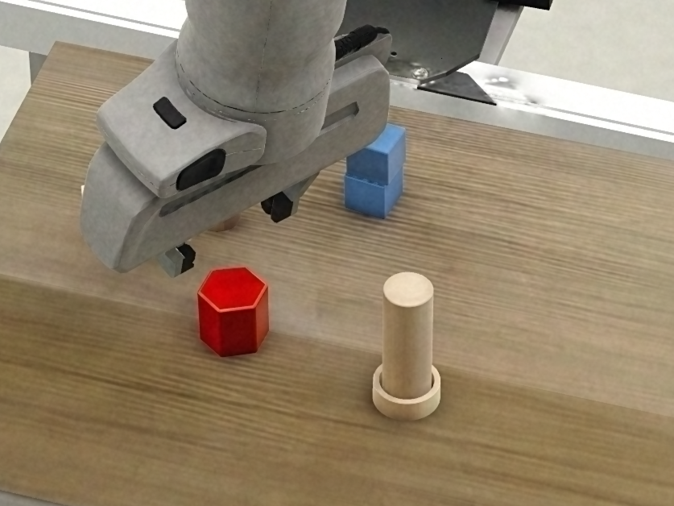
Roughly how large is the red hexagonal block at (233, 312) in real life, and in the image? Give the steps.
Real size ≈ 5.3 cm
Edges: (231, 267), (236, 355)
Size in pixels = sqrt((236 - 231)^2 + (355 - 267)^2) = 88 px
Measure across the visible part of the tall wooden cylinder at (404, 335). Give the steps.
Real size ≈ 2.9 cm
Edges: (382, 335), (432, 336)
Size in pixels = sqrt((432 - 382)^2 + (336 - 335)^2) = 50 px
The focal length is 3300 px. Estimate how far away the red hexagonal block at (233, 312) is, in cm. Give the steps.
Depth = focal length * real size / size in pixels = 3300 * 5.3 / 88 = 198.8 cm
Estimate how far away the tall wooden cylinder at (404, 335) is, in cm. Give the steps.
Depth = focal length * real size / size in pixels = 3300 * 2.9 / 50 = 191.4 cm
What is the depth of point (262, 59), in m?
1.768
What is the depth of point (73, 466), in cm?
193.4
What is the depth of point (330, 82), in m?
1.829
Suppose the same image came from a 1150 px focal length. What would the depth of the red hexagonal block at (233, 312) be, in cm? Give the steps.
Depth = focal length * real size / size in pixels = 1150 * 5.3 / 88 = 69.3 cm
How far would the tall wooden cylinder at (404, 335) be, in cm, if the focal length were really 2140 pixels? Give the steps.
Depth = focal length * real size / size in pixels = 2140 * 2.9 / 50 = 124.1 cm
